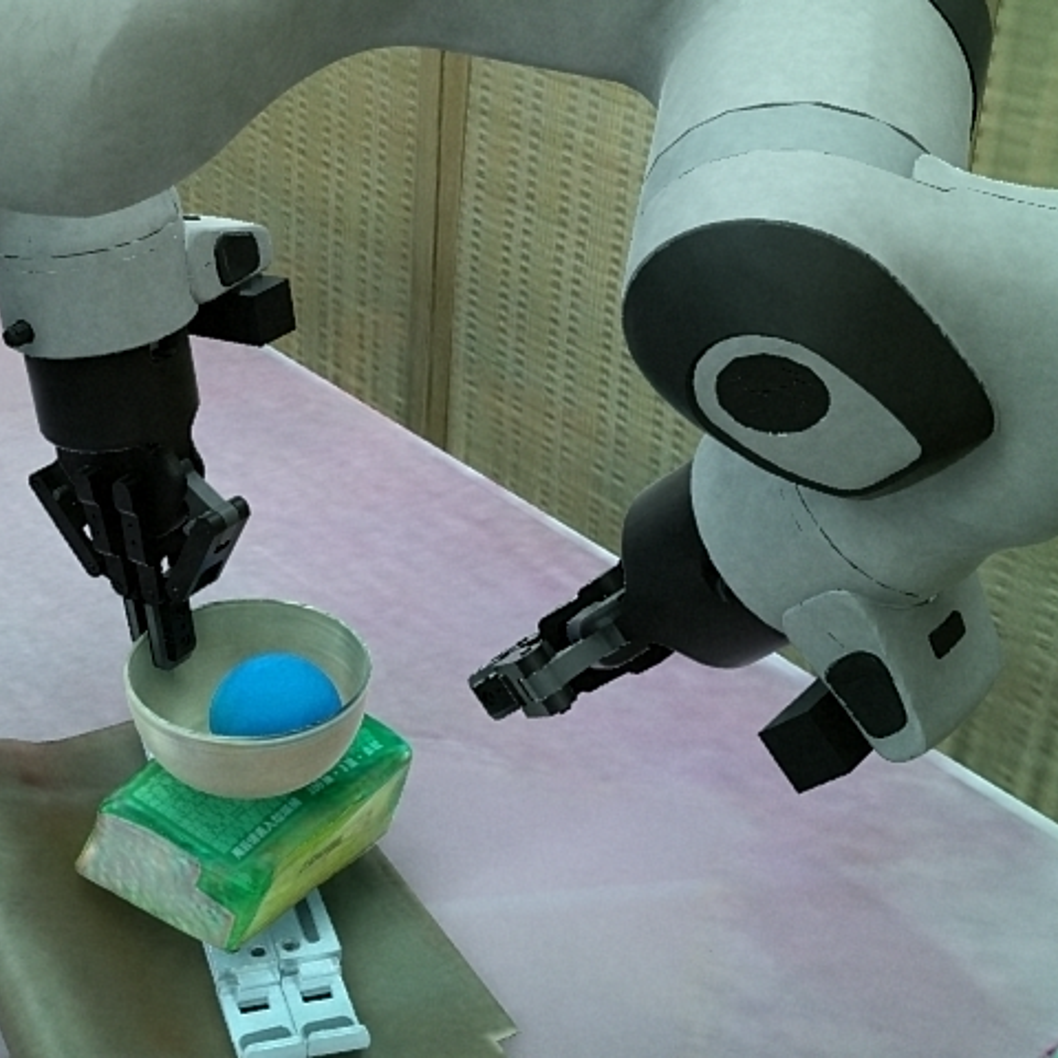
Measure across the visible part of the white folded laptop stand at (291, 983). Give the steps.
True span ≈ 5.9 cm
Edges: (221, 1007), (340, 967)
Apparent span = √((340 − 221)² + (1007 − 967)²) = 126 px
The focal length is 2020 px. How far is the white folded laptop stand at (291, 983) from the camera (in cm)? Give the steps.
Depth = focal length × true span / apparent span = 2020 × 5.9 / 126 = 94.6 cm
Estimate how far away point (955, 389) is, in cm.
56.5
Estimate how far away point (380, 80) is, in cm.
178.7
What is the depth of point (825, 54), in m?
0.583
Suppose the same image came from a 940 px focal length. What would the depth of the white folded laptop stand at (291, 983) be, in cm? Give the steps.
Depth = focal length × true span / apparent span = 940 × 5.9 / 126 = 44.0 cm
